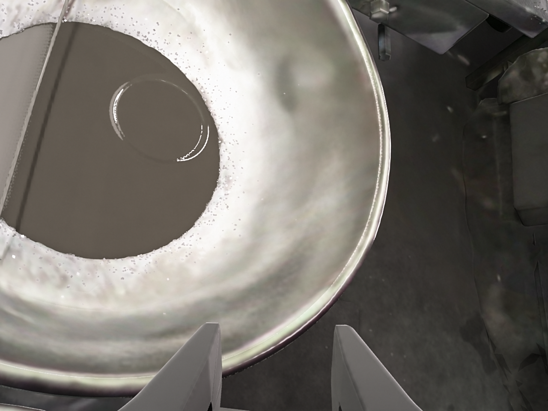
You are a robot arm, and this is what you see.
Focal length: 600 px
> Give me the depth of the spot at pixel x=269, y=403. Report lengths in m.
1.309
> I'd like the distance from the camera to the spot at pixel x=397, y=85. Report lengths in m.
1.923
> How far does the camera sit from the spot at pixel x=215, y=93? Report lengths in m.
0.402
> Check whether the spot at pixel x=153, y=337 lies at a greater depth than the spot at pixel x=317, y=386. (yes/no)
no
> In this picture, how far from the camera is the spot at pixel x=41, y=53? Report lengths in m.
0.357
